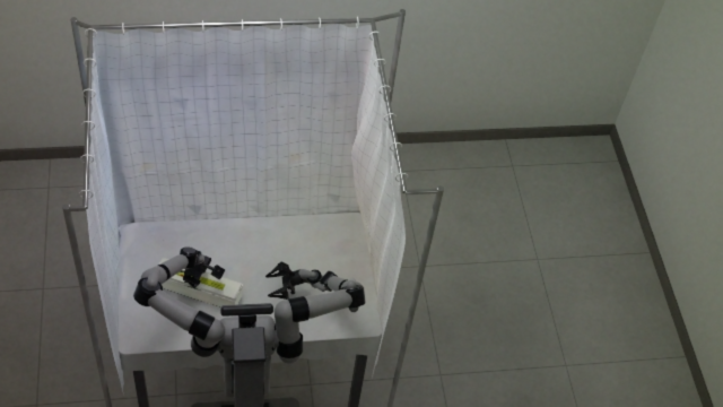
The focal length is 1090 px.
Of the surface at <449, 347> and the surface at <166, 245>, the shallower in depth is the surface at <166, 245>.
The distance from the camera to the surface at <538, 286> is 5.36 meters.
From the surface at <32, 260> to the surface at <14, 340> it is 0.44 meters.
Of the surface at <32, 260> and the surface at <223, 300>, the camera is farther from the surface at <32, 260>.
